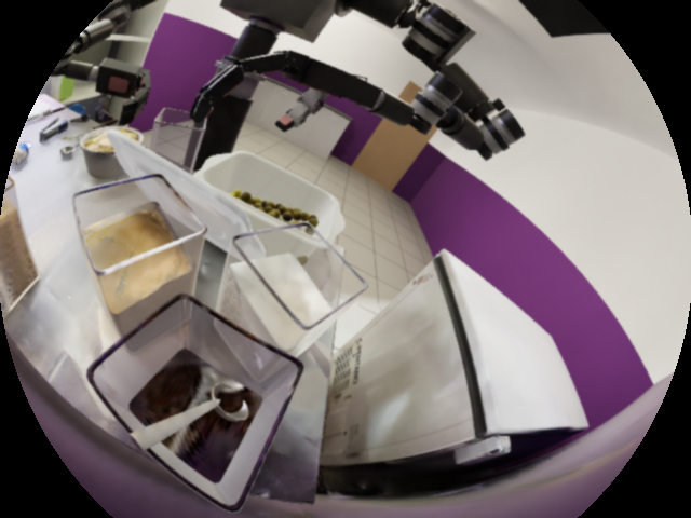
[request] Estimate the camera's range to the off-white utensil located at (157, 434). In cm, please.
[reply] about 6 centimeters
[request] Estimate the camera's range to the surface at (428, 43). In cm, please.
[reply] about 45 centimeters
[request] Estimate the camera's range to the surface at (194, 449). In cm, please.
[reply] about 11 centimeters
